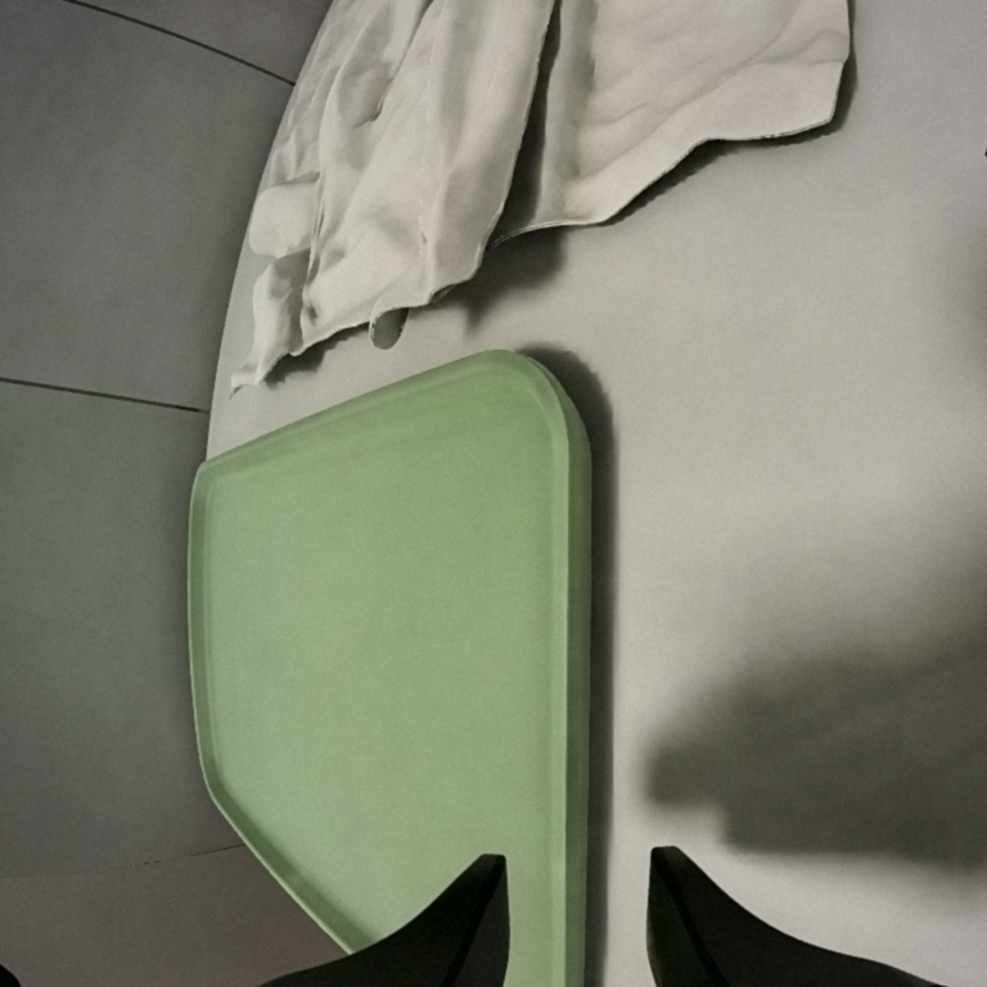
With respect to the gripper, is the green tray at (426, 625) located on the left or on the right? Easy: left.
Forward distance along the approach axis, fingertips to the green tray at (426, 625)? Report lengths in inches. It's 3.1 in.
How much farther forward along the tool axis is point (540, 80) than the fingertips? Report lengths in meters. Looks like 0.040 m.
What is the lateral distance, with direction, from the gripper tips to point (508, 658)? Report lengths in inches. That's 0.8 in to the left.
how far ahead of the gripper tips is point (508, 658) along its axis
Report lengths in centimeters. Around 5.5 cm to go.
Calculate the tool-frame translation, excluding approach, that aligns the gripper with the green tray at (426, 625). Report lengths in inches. It's 2.0 in to the left and 1.7 in up in the gripper's frame.
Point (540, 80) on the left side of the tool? yes
